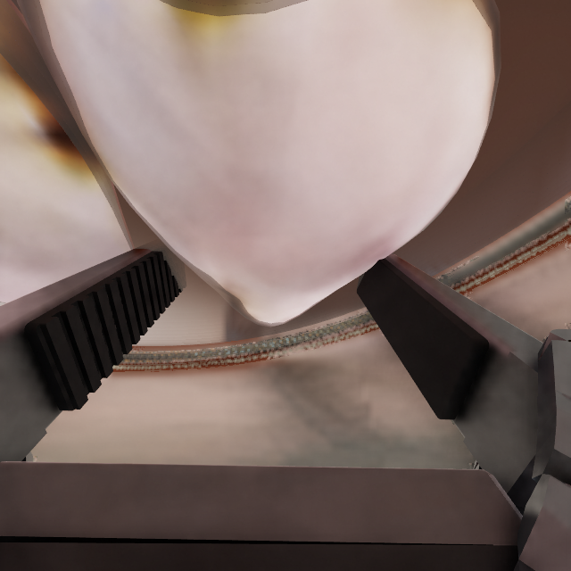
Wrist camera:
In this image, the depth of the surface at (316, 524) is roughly 0.7 inches.
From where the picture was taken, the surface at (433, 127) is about 2.0 inches away.
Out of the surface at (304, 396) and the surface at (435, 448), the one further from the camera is the surface at (304, 396).
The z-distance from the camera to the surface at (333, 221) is 2.5 inches.
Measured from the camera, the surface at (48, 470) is 0.8 inches away.
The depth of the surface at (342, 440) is 3.9 inches.
